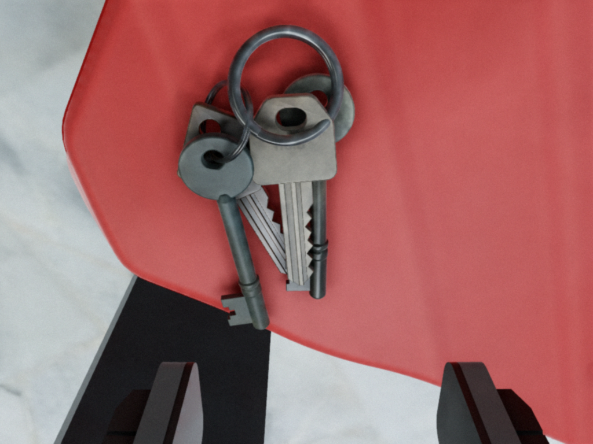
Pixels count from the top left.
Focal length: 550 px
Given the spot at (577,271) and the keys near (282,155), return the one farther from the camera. The spot at (577,271).
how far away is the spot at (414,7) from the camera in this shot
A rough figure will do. Roughly 15 cm.
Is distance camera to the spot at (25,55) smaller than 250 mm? No.
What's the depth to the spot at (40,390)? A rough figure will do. Roughly 81 cm.
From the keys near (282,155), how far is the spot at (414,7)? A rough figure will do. Roughly 5 cm.
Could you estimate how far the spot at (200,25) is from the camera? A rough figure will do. Roughly 15 cm.
